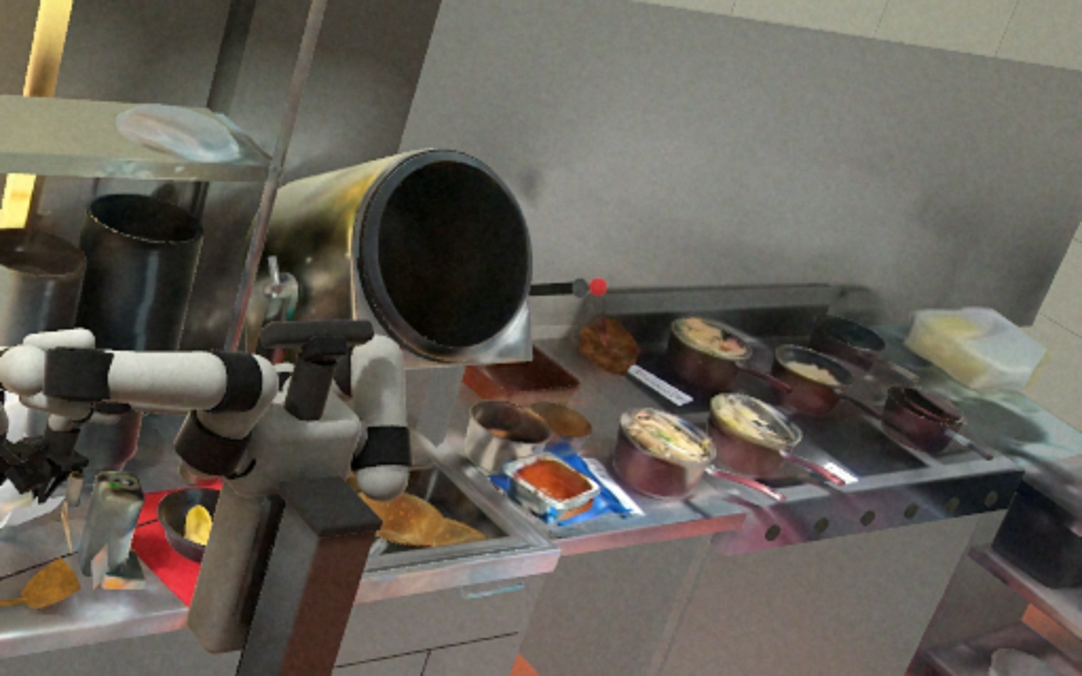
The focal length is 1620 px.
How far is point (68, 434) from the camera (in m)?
2.73
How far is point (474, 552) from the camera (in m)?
3.18
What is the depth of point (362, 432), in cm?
248.2
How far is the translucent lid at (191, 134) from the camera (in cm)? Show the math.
Physical span ≈ 22.2 cm
Opposite edges: (116, 120), (238, 144)
Span in pixels = √((238 - 116)² + (144 - 120)²) = 124 px
Depth = focal length × physical span / span in pixels = 1620 × 22.2 / 124 = 290.0 cm
